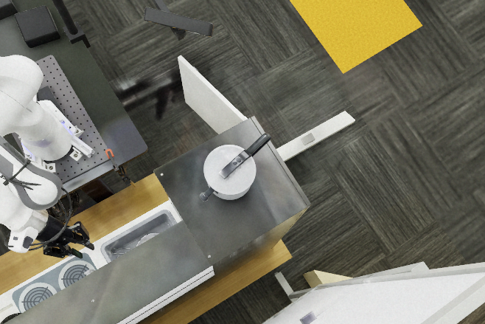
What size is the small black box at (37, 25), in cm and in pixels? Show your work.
Actual size ≈ 12.4 cm
Edge pixels: (20, 33), (53, 19)
Apparent size = √((53 − 20)² + (33 − 19)²) = 36 px
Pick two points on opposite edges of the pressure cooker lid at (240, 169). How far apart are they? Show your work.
Actual size ≈ 11.5 cm
Edge pixels: (234, 145), (246, 189)
Apparent size = √((246 − 234)² + (189 − 145)²) = 46 px
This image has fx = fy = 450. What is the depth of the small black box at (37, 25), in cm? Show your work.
Depth = focal length × actual size ÷ apparent size = 450 × 12.4 ÷ 36 = 155.0 cm
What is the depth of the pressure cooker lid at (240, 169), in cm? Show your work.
Depth = focal length × actual size ÷ apparent size = 450 × 11.5 ÷ 46 = 112.5 cm
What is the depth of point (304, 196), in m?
1.200
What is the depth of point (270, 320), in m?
1.627
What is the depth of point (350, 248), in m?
2.392
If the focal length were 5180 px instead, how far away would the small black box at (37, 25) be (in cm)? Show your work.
Depth = focal length × actual size ÷ apparent size = 5180 × 12.4 ÷ 36 = 1784.2 cm
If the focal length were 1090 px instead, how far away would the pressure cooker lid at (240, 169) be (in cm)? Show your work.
Depth = focal length × actual size ÷ apparent size = 1090 × 11.5 ÷ 46 = 272.5 cm
